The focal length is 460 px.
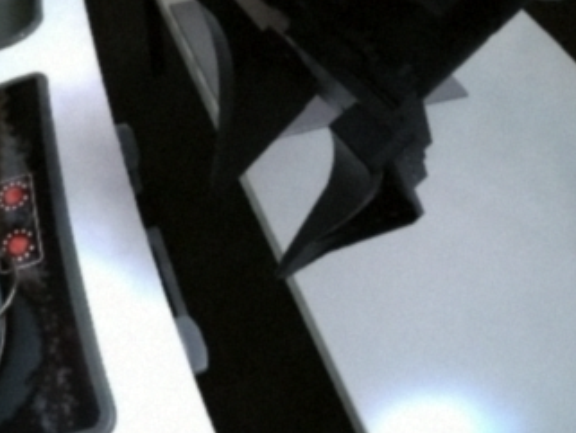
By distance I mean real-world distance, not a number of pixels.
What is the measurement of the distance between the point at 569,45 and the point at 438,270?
66.98 inches

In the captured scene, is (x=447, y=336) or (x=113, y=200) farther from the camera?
(x=447, y=336)

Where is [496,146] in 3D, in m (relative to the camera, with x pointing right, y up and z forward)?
(0.252, 0.085, 0.508)

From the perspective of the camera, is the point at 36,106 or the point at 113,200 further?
the point at 36,106

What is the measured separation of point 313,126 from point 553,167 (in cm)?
31.2

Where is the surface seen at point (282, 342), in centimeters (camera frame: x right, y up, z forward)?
(-0.8, -22.3, 79.0)

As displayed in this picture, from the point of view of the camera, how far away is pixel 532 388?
0.36 meters

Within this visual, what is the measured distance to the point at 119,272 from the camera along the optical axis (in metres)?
0.24

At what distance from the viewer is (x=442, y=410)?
339mm

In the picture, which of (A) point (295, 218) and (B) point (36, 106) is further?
(A) point (295, 218)

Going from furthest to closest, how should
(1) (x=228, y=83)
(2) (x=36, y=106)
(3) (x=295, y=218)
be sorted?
1. (3) (x=295, y=218)
2. (2) (x=36, y=106)
3. (1) (x=228, y=83)

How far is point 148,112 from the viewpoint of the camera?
103.5 cm

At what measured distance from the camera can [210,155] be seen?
0.99 metres

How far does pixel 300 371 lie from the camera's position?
0.77 m

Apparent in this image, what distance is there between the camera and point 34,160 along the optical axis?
0.27 meters

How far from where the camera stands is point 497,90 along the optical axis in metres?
0.57

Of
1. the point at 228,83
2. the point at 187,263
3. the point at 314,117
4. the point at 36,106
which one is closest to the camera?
the point at 228,83

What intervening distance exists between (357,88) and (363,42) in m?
0.02

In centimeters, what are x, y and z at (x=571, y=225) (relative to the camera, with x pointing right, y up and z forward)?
(33.2, -0.7, 46.3)

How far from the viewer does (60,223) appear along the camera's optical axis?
244 mm

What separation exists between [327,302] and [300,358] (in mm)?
438

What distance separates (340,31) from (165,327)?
0.17 m

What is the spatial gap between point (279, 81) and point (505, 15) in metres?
0.11
